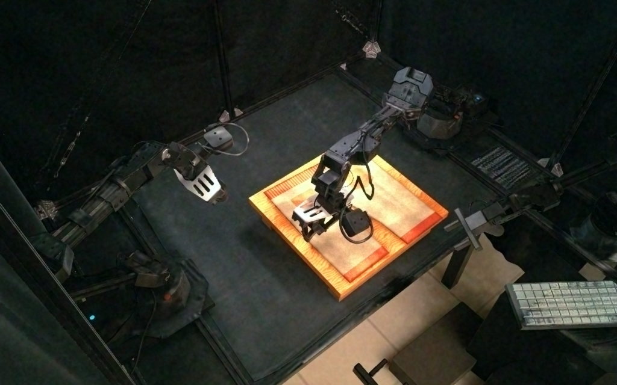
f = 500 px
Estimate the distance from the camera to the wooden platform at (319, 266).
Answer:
Around 1.14 m
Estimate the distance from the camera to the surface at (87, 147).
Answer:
Around 1.33 m
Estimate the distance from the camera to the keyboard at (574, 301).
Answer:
Around 1.45 m
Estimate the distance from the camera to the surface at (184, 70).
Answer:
Around 1.42 m
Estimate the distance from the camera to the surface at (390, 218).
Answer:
Around 1.23 m
